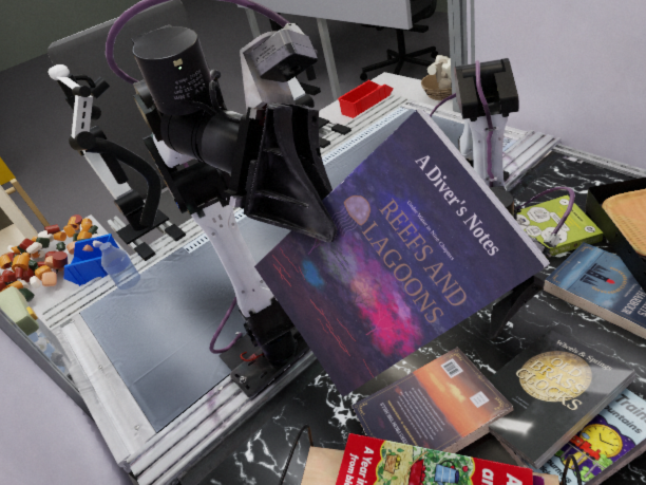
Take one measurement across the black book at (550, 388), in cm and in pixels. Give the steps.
True span ≈ 15.3 cm
Edge pixels: (518, 354), (584, 425)
Span in pixels = sqrt((584 - 518)^2 + (425 - 354)^2) = 97 px
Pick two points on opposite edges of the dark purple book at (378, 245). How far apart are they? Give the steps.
True span ≈ 14.9 cm
Edge pixels: (333, 190), (447, 330)
Span in pixels = sqrt((447 - 333)^2 + (330 - 190)^2) = 181 px
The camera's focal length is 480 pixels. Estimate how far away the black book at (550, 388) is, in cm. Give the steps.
Distance from the camera = focal length * true span / span in pixels = 480 * 15.3 / 97 = 75.7 cm
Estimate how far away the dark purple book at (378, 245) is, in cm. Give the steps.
Distance from the camera = focal length * true span / span in pixels = 480 * 14.9 / 181 = 39.5 cm
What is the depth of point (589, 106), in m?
1.19
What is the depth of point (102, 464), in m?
0.79
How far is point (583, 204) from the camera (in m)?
1.08
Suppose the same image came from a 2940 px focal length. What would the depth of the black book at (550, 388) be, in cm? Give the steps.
Distance from the camera = focal length * true span / span in pixels = 2940 * 15.3 / 97 = 463.7 cm
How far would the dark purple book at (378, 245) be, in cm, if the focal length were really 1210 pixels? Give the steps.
Distance from the camera = focal length * true span / span in pixels = 1210 * 14.9 / 181 = 99.6 cm
